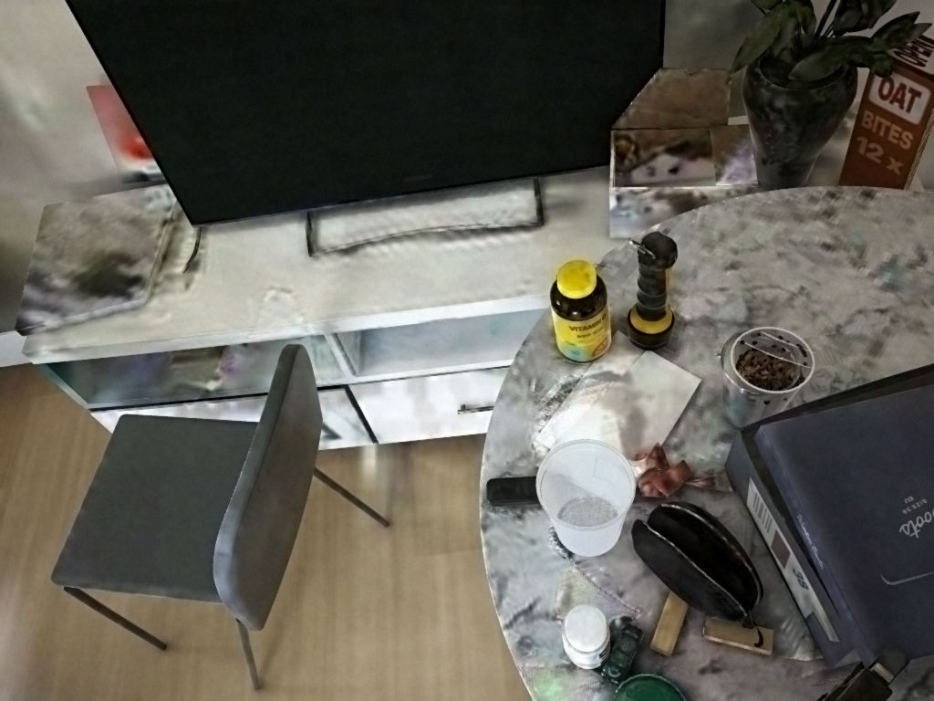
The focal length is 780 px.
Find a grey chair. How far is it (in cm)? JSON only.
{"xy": [211, 523], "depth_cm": 139.7}
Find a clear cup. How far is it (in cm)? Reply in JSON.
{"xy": [764, 367], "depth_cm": 100.0}
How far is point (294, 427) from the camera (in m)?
1.253
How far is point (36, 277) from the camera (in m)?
1.613
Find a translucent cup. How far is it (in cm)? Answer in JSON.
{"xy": [597, 494], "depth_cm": 104.6}
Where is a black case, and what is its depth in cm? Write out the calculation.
Position in the image: (700, 539)
Opposite edges: (651, 512), (750, 611)
Size in the image = sqrt((750 - 651)**2 + (611 - 512)**2) = 140 px
True size ~ 15.9 cm
Depth = focal length * true size / size in the image = 780 * 15.9 / 140 = 88.6 cm
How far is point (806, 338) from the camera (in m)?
1.140
